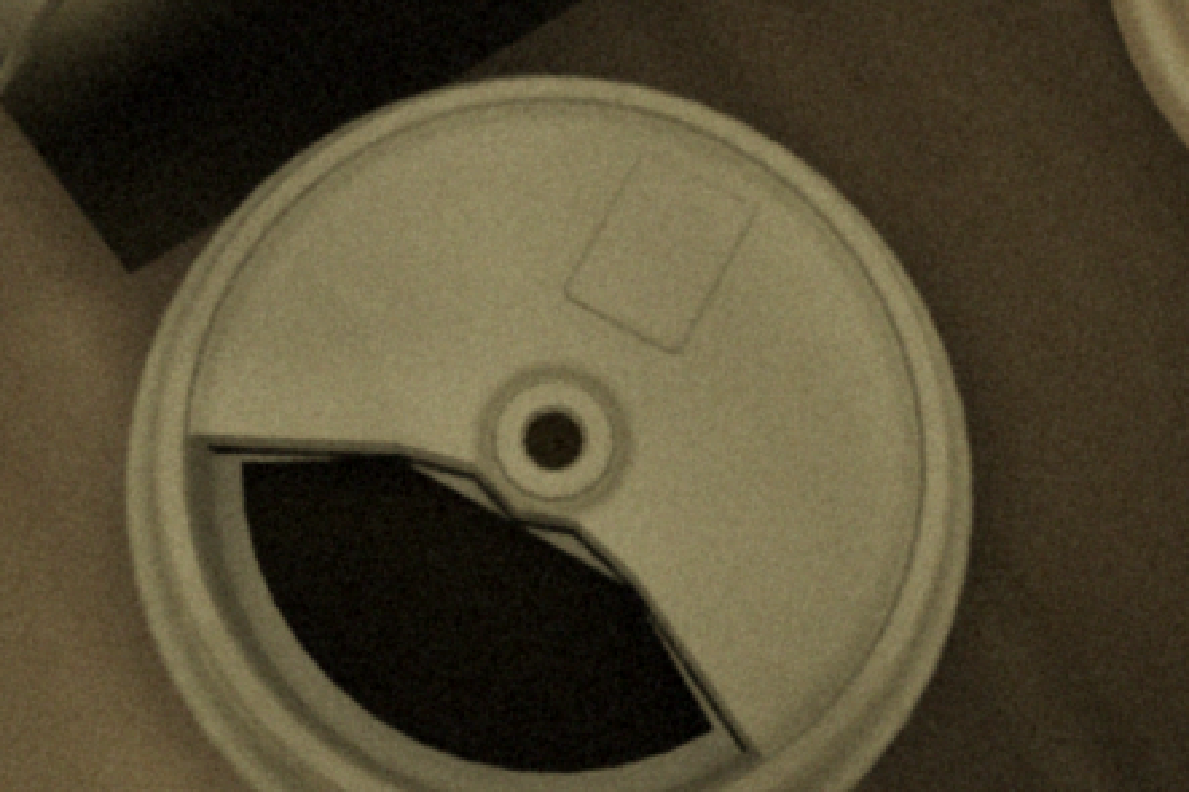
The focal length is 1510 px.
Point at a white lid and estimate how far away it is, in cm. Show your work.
Position in the image: (551, 304)
Endpoints: (126, 491), (970, 491)
Size in the image = 970 − 126 = 844 px
Physical size ≈ 8.9 cm
Distance = focal length × physical size ÷ size in the image = 1510 × 8.9 ÷ 844 = 15.9 cm
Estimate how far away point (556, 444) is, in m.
0.155
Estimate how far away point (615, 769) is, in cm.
15.7
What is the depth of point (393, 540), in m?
0.159
